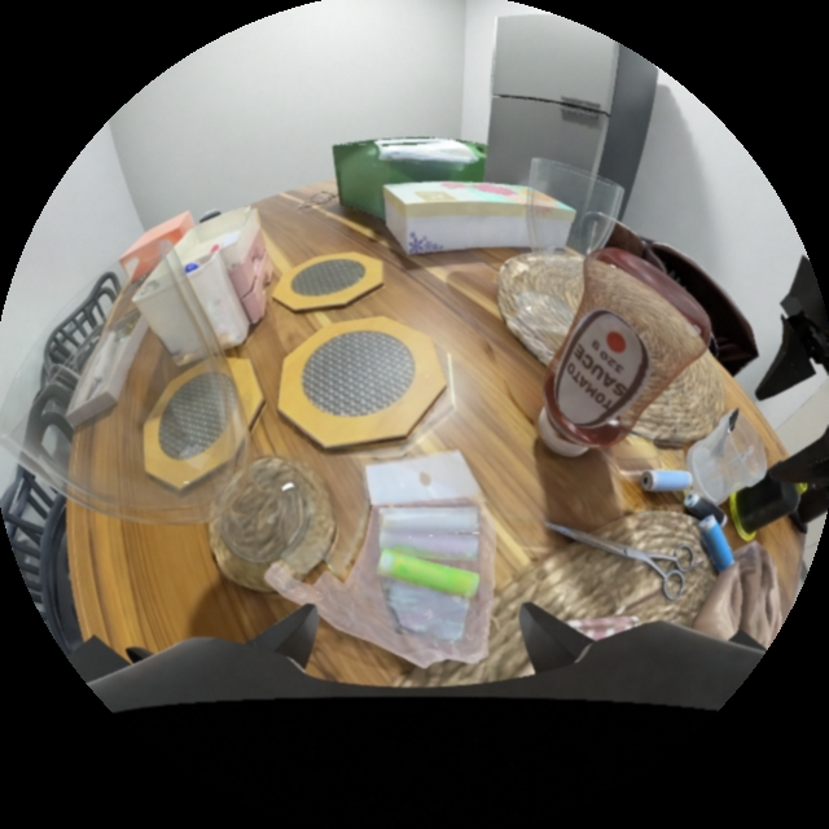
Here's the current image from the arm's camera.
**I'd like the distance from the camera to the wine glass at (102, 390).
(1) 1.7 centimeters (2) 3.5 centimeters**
(2)

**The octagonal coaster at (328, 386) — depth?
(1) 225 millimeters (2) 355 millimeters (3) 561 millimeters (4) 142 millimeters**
(1)

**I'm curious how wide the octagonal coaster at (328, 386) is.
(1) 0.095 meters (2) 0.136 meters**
(2)

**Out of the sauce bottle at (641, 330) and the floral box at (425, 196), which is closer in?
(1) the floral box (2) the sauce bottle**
(2)

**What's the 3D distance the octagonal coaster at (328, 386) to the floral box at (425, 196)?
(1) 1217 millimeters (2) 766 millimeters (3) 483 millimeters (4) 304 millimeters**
(4)

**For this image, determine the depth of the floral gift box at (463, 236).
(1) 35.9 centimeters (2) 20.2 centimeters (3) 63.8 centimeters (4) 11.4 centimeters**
(1)

